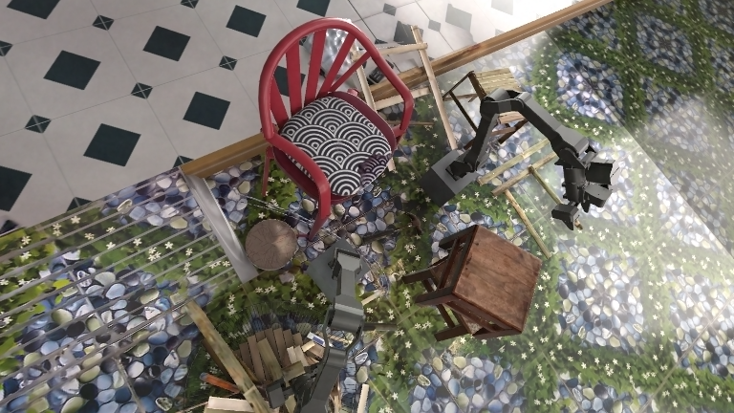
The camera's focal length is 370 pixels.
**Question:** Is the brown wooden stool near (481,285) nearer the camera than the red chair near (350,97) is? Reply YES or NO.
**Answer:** YES.

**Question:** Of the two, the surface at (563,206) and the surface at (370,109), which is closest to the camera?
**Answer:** The surface at (563,206).

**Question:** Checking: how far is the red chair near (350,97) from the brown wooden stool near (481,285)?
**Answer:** Roughly 72.1 centimetres.

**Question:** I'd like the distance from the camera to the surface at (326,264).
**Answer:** Roughly 117.9 centimetres.

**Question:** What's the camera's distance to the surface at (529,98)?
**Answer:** Roughly 101.7 centimetres.

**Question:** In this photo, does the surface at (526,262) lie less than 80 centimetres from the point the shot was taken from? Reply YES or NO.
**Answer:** NO.

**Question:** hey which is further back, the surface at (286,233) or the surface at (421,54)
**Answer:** The surface at (421,54).

